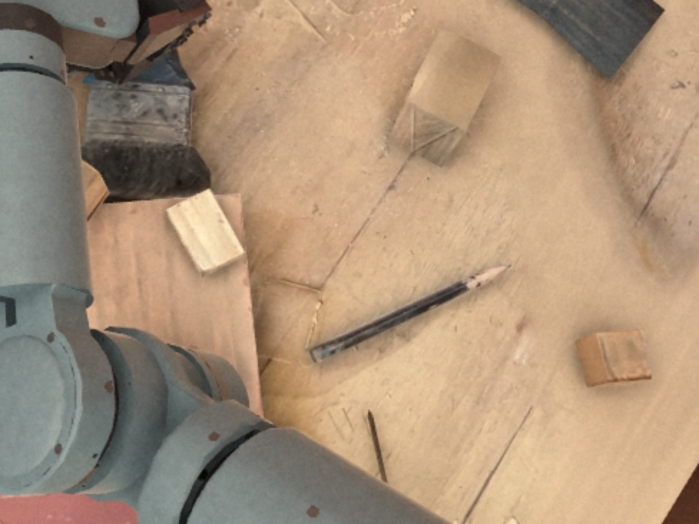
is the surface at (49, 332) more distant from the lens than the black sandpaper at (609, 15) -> No.
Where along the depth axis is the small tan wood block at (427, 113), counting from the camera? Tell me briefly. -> Maybe 468 millimetres.
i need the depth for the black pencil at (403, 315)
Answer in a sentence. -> The depth is 461 millimetres.
